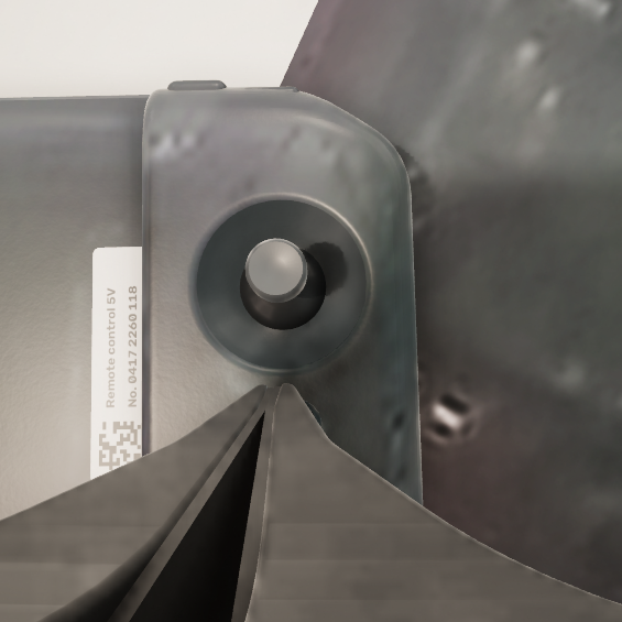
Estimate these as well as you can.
From this vantage point, how far off is the surface at x=607, y=238, in centimetres? Just the number.
13.9

What is the distance between the camera and the surface at x=95, y=68, in centimetres? Just the number.
14.2

What is the depth value of the surface at x=503, y=621, in centimetres? Just the number.
2.4

Camera distance of the surface at x=552, y=465, in centimetres? Just the number.
13.5

Could you figure out which of the surface at x=341, y=52 and the surface at x=290, y=173 is farther away?
surface at x=341, y=52

What is the Euclidean distance between the surface at x=341, y=52 and the surface at x=607, y=238, in centimetres? Just the number.
6.8

please estimate depth for the surface at x=110, y=188
Report lengths in centimetres. Just the number.
12.6

Between the surface at x=110, y=188 and the surface at x=95, y=68, what's the distance, in centimetres? Just the number.
3.4

